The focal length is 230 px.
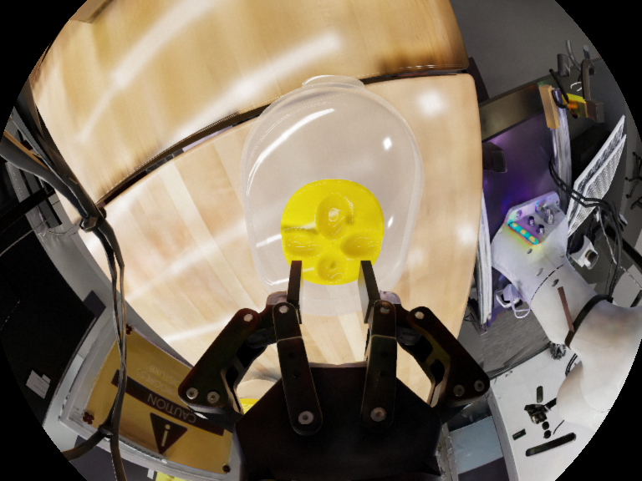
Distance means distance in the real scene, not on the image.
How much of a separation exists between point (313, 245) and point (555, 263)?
1.270 ft

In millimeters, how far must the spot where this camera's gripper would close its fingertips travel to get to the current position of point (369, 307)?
43

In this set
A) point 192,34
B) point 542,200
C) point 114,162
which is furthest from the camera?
point 542,200

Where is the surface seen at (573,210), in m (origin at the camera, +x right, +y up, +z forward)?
(0.507, 0.061, 0.259)

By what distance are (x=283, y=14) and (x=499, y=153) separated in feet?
0.865

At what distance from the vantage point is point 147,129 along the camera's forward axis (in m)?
0.172

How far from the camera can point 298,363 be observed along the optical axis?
0.270 ft

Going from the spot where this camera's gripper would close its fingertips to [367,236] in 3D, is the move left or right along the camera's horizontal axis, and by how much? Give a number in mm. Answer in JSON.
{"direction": "right", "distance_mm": 33}

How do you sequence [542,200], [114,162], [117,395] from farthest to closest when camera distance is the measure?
1. [542,200]
2. [114,162]
3. [117,395]

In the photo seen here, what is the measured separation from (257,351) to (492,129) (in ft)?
1.371

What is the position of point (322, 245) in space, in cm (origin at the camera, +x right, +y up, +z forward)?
(0.1, -0.4, 19.0)

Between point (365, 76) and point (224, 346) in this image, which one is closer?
point (224, 346)

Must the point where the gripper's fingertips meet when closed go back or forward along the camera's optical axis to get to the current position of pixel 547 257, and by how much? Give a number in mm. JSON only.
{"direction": "forward", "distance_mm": 93}

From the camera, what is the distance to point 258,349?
114 mm

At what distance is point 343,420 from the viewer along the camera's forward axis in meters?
0.067

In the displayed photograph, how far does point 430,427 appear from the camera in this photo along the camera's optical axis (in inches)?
2.38

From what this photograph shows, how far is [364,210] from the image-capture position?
6.78 inches

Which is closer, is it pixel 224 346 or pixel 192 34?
pixel 224 346

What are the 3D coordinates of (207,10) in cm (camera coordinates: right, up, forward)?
(-10.1, 20.5, 11.3)

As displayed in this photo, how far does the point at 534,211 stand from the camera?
0.315m

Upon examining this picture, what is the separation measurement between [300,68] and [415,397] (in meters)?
0.228

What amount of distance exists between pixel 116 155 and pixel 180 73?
128 millimetres

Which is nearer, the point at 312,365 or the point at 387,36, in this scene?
the point at 312,365

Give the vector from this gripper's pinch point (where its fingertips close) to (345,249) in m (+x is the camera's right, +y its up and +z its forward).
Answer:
(0.014, 0.013, 0.036)

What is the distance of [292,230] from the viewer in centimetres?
18.3

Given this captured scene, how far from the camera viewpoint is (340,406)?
0.236 ft

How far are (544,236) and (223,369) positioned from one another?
18.55 inches
